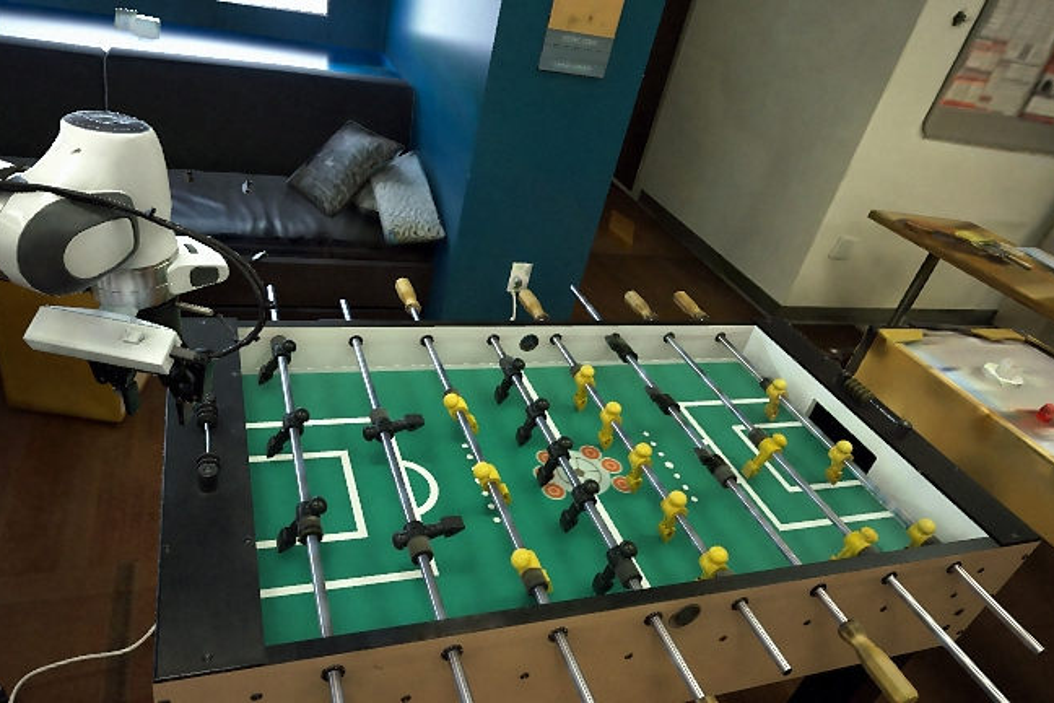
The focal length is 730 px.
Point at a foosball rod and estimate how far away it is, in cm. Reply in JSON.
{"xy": [771, 446], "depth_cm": 140.6}
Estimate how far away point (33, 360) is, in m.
2.178
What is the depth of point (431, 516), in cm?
121.0
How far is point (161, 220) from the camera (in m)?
0.637
